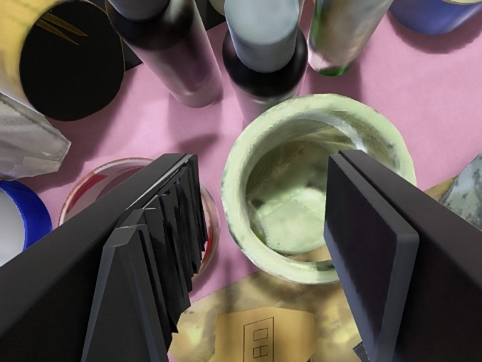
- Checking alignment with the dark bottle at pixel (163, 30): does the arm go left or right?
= left
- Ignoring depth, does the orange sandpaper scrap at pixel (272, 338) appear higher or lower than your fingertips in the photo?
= Lower.
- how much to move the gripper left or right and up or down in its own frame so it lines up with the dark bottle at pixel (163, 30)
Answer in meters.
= left 0.035 and up 0.049
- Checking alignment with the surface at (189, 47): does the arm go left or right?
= left
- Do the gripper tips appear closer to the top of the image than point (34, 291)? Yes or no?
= Yes.
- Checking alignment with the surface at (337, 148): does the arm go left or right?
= right
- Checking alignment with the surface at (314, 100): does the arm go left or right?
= right
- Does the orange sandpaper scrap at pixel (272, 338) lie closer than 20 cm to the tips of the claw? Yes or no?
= Yes.
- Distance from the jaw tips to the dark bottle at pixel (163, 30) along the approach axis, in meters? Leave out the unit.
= 0.041
